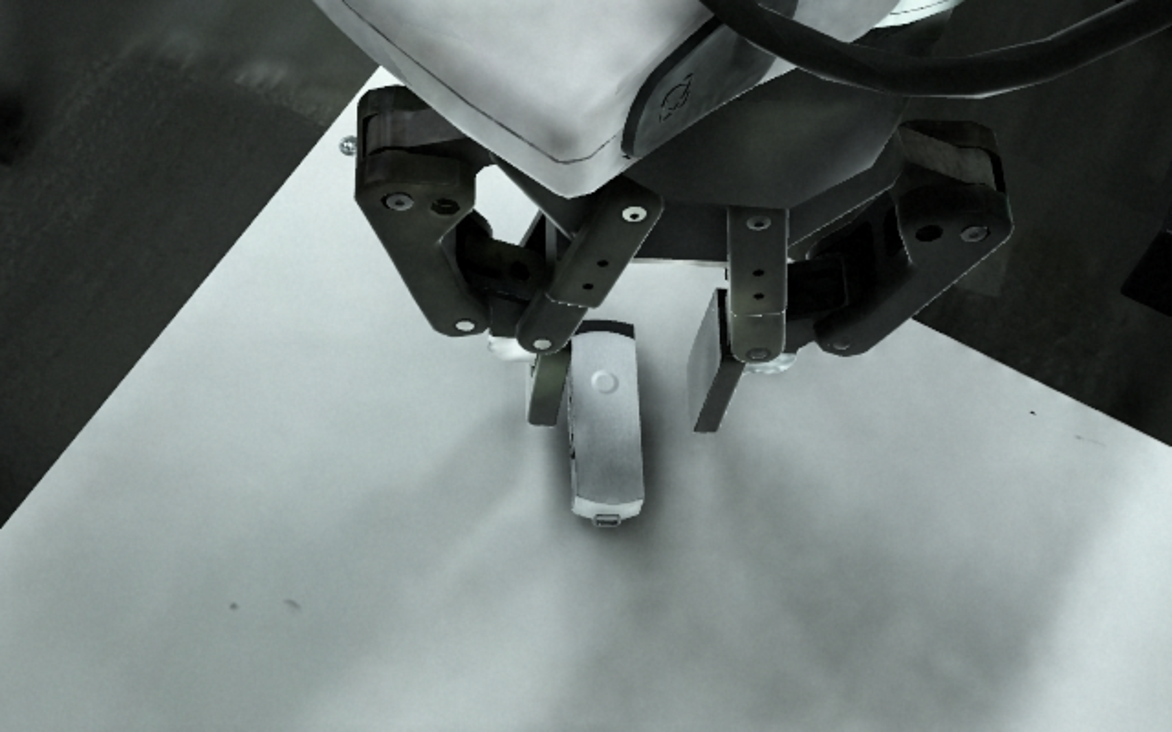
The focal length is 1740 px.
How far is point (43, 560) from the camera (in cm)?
41.1
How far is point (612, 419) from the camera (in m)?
0.440
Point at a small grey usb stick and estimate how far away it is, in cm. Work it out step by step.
Location: (607, 379)
Edge pixels: (569, 424), (638, 422)
Apparent size = √((638 − 569)² + (424 − 422)²) = 69 px
Actual size ≈ 1.8 cm
Distance from the camera = focal length × actual size / apparent size = 1740 × 1.8 / 69 = 45.4 cm
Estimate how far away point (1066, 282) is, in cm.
157.0
